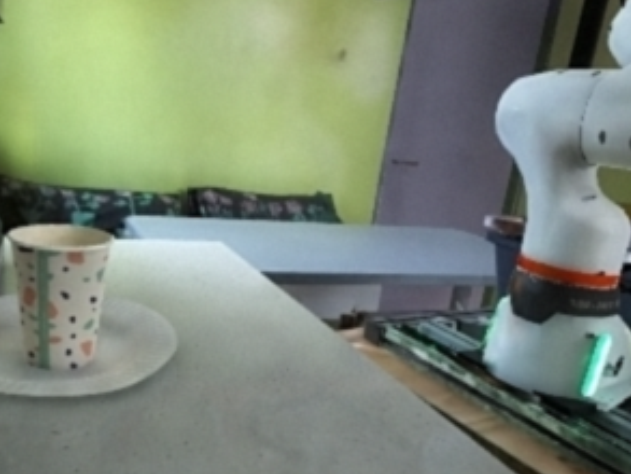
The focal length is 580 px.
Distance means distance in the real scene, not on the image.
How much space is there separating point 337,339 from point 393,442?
0.203m

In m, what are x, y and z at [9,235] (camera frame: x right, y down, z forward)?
(-0.247, -0.001, 0.435)

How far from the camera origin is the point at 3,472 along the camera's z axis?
322 mm

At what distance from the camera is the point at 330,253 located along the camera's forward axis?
6.173 ft

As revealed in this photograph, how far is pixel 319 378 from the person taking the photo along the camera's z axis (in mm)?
535

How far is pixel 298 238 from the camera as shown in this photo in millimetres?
2051

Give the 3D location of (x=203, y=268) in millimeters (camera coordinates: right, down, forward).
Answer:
(-170, 48, 846)

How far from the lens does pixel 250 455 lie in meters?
0.392

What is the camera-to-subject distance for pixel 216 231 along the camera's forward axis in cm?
197.0

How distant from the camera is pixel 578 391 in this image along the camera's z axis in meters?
0.767

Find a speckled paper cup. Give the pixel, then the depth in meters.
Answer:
[50, 285], 0.431 meters

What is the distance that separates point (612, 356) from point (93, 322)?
64.2cm

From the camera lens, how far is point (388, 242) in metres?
2.195
